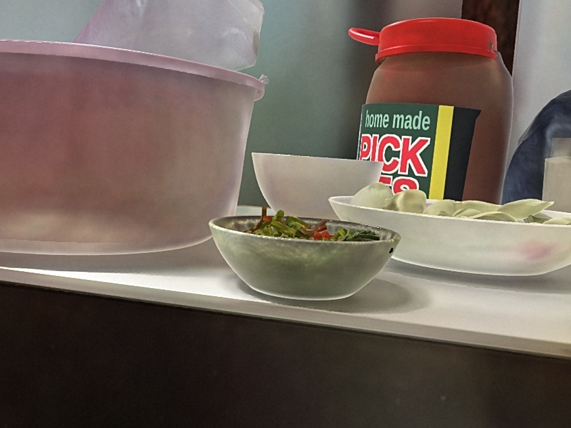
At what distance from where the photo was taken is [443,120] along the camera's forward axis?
1.940 feet

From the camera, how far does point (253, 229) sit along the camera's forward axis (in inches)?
12.88

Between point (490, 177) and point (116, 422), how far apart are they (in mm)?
461

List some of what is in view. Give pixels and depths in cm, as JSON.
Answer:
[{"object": "pink plastic container", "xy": [49, 185], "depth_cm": 31.0}]

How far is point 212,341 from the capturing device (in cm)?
25.8

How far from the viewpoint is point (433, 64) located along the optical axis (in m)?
0.601

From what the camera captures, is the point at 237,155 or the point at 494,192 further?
the point at 494,192

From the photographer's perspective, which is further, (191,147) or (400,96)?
(400,96)

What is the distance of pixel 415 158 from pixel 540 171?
0.381 ft

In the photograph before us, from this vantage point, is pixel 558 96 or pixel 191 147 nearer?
pixel 191 147

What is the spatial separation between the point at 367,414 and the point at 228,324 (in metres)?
0.067

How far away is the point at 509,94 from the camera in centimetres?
61.9

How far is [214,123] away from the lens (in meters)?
0.358

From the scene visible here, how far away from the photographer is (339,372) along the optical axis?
9.67 inches

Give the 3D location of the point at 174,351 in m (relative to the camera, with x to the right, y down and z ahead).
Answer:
(-0.047, 0.059, 0.262)

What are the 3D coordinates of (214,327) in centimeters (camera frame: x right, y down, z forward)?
(-3.0, 4.8, 25.8)

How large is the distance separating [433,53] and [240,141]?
301 mm

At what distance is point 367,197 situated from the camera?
0.463 m
